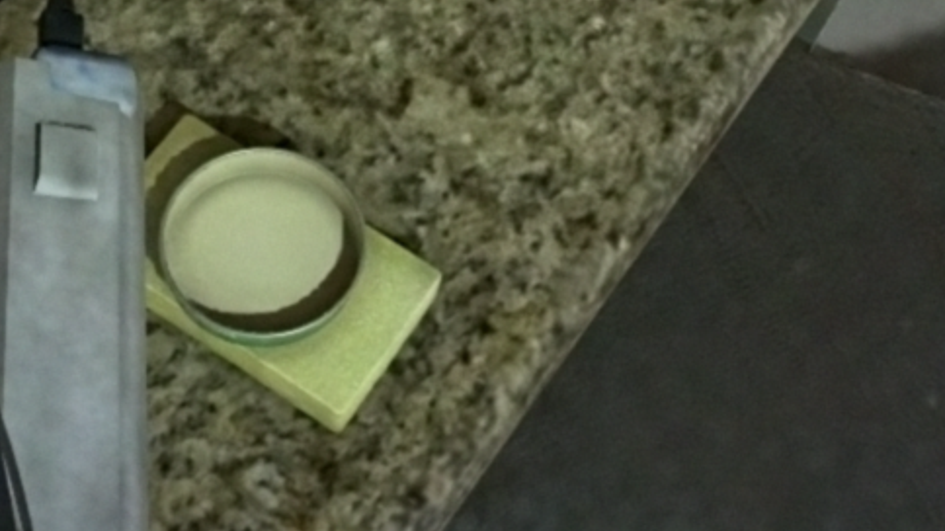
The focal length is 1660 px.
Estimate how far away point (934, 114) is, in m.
1.08
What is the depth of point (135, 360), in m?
0.39
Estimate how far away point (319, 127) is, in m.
0.65
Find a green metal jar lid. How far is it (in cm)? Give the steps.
Pixel: (252, 213)
Edge pixels: (158, 246), (366, 246)
Size in pixels = 366 - 158 = 208 px
Real size ≈ 7.4 cm
Depth = focal length × real size / size in pixels = 1660 × 7.4 / 208 = 59.1 cm
